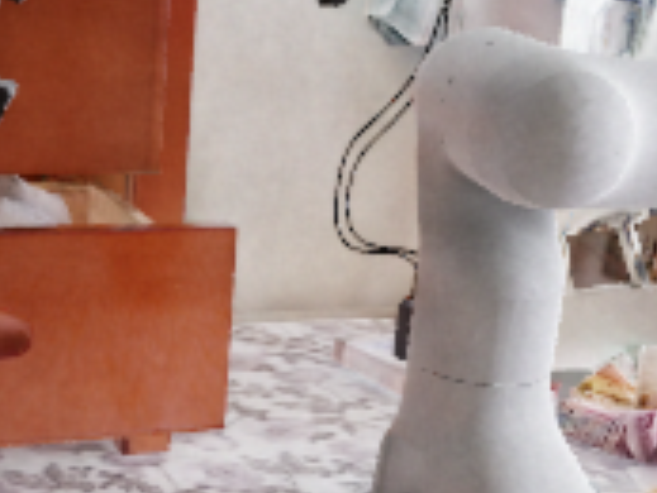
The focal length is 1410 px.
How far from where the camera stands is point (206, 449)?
1273 mm

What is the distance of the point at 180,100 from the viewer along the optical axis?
1.178 meters

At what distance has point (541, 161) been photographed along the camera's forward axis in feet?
3.053

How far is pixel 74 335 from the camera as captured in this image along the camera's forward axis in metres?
0.930

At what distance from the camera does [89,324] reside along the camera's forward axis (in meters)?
0.933

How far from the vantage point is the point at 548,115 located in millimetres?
925

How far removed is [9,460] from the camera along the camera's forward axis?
1.206m

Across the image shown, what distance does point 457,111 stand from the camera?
1.000 m

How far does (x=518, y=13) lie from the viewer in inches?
59.52
